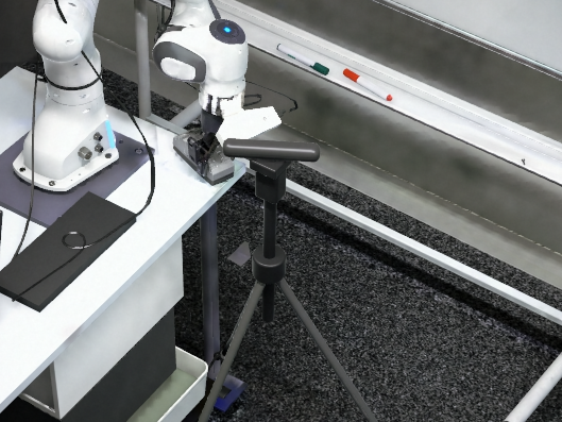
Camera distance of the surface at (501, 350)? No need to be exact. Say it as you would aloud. Three hundred ninety-four centimetres
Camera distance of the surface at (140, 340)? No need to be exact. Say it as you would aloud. Three hundred thirty-five centimetres
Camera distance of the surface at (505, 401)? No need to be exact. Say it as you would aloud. Three hundred eighty-two centimetres
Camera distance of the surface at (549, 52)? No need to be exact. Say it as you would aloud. Three hundred twenty-eight centimetres
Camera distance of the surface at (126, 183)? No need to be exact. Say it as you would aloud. Three hundred twenty-eight centimetres
